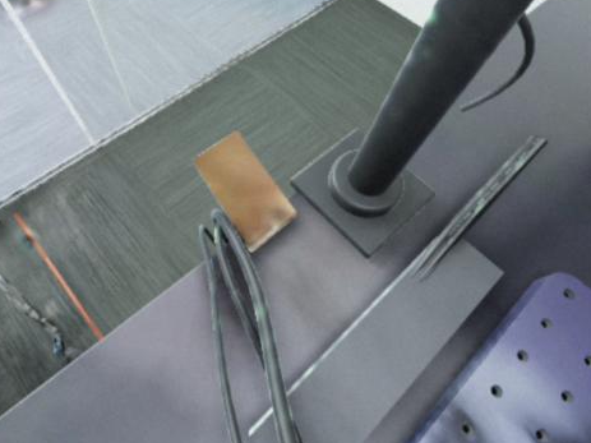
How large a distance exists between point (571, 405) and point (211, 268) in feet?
0.644

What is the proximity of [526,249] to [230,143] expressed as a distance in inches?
8.12

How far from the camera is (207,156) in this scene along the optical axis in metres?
0.232

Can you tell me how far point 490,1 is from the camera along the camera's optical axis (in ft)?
0.379

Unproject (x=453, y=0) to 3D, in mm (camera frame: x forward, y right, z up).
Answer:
(121, 51, 73)

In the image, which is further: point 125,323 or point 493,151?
point 493,151

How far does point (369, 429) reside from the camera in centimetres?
17.1

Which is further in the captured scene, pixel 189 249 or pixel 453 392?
pixel 189 249

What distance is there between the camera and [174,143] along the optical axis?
3.873 ft

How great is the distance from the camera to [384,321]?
0.193m

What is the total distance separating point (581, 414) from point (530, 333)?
0.040m

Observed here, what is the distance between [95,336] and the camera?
0.892 m

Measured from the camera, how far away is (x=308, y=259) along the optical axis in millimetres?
220

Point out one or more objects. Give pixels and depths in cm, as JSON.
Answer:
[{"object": "orange-brown rectangular block", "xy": [254, 213], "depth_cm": 21.9}]

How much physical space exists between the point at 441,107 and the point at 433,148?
12.1 centimetres

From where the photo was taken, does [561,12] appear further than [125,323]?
Yes

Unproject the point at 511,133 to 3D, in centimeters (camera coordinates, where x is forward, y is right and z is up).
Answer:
(28.8, 16.0, 6.7)

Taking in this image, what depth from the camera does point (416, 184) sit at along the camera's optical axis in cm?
24.7
